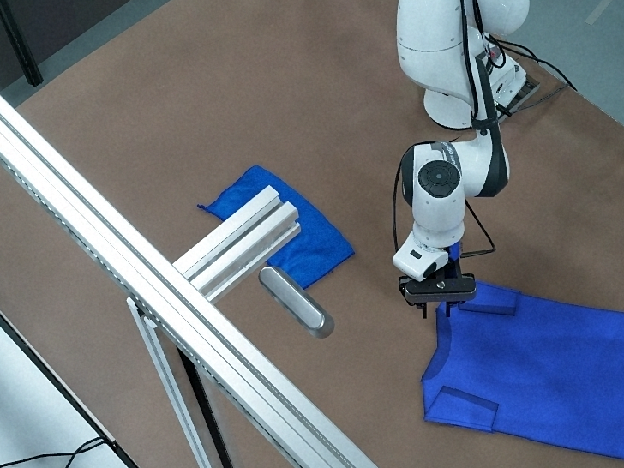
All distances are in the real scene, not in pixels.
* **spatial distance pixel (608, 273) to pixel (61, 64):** 2.00 metres
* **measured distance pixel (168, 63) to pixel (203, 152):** 0.26 metres
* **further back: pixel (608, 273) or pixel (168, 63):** pixel (168, 63)
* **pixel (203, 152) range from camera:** 2.51 metres
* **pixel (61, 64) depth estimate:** 3.64 metres
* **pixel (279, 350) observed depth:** 2.25 metres
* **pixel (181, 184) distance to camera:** 2.47 metres
